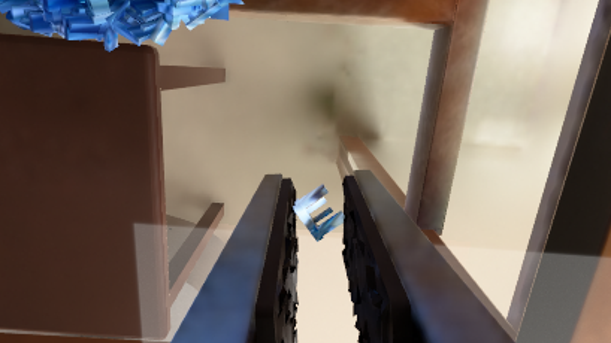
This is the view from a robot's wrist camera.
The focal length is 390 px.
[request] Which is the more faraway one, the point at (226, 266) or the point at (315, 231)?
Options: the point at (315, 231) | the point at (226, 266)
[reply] the point at (315, 231)
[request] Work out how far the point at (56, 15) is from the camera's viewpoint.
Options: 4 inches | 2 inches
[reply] 4 inches
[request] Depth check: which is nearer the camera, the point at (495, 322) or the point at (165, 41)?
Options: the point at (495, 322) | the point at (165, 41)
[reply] the point at (495, 322)
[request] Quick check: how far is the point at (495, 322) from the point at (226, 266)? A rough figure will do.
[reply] 1 inch
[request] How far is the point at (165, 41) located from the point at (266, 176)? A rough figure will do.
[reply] 2 inches
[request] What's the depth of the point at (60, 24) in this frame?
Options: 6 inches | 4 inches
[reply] 4 inches
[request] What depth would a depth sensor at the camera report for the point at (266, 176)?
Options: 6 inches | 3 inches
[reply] 3 inches
